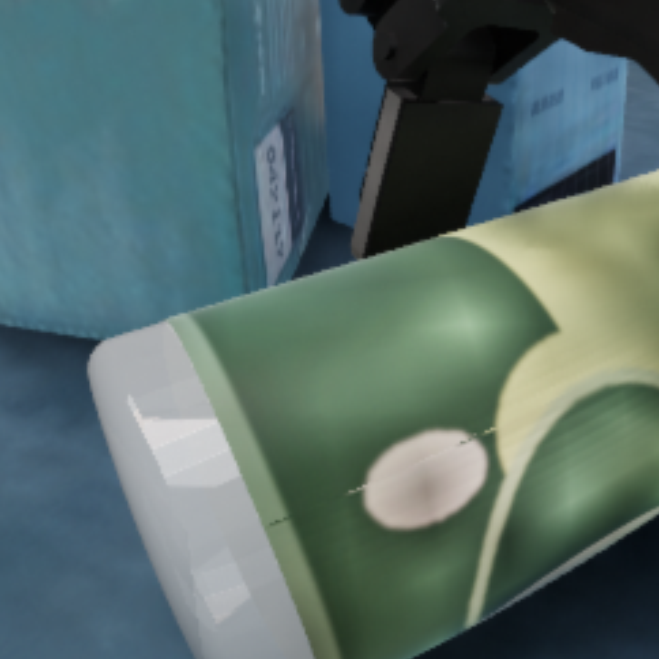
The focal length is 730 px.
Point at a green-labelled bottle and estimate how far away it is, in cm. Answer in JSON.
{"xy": [575, 407], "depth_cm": 9.3}
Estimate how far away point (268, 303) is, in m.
0.096
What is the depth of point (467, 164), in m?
0.139
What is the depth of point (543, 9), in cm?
11.1
